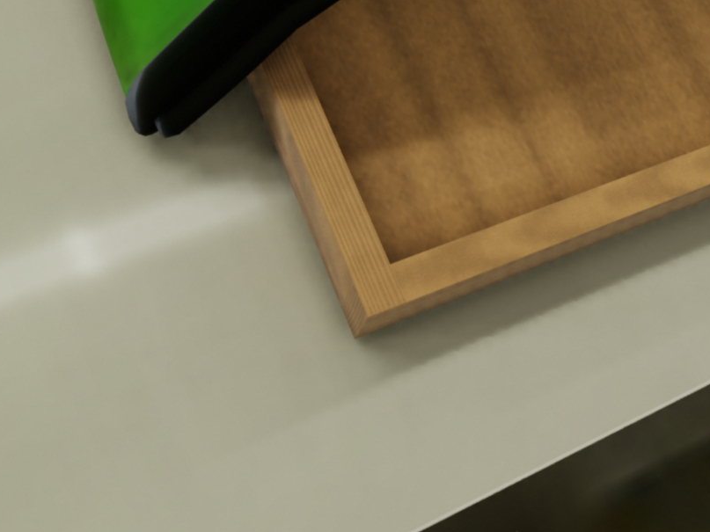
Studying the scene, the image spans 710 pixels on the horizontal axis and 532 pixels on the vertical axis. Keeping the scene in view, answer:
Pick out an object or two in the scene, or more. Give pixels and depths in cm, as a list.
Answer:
- wooden tray wall (275, 88): 12.2 cm

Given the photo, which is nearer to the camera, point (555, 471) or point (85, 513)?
point (85, 513)

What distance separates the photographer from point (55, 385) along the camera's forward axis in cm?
12.6

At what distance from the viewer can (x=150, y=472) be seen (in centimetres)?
12.3

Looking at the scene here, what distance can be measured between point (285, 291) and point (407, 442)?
4.3cm

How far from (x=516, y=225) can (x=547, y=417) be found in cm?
4.7

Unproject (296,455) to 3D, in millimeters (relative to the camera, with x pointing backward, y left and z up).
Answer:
(-126, 12, -40)

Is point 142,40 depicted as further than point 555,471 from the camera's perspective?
No

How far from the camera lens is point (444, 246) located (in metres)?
0.12

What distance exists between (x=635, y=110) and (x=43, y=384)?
152 millimetres

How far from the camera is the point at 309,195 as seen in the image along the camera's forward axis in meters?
0.12

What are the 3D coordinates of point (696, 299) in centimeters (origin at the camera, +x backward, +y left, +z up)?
(-14.6, -8.5, -0.8)

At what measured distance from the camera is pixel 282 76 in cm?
12.3

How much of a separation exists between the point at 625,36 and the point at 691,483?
1037 mm

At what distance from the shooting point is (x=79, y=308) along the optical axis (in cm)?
13.0

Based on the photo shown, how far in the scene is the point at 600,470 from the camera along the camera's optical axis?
96.0 cm

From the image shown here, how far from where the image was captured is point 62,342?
0.13 metres

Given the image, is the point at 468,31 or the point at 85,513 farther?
the point at 468,31
